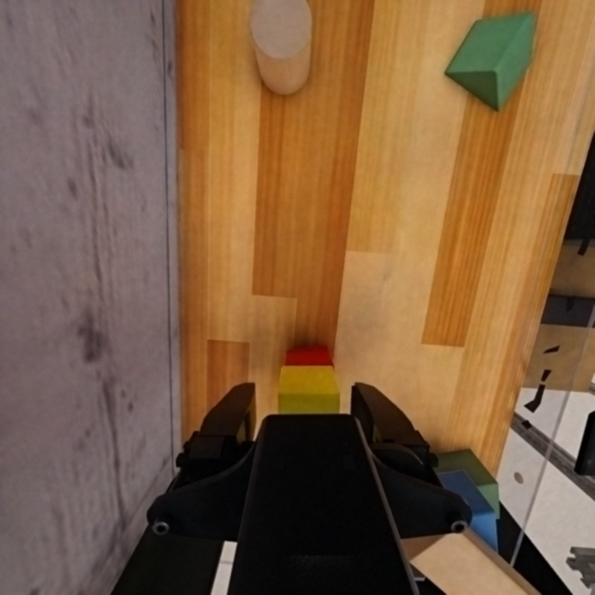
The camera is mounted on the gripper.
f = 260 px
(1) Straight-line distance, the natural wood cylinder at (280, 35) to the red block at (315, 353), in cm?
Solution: 16.6
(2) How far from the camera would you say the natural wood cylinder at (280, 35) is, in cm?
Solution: 11.8
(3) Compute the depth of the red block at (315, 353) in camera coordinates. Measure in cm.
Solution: 16.7
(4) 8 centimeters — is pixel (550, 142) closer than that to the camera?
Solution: No.
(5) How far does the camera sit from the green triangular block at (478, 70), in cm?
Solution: 13.3
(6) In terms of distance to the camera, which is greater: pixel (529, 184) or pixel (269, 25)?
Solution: pixel (529, 184)
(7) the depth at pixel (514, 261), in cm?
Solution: 16.7
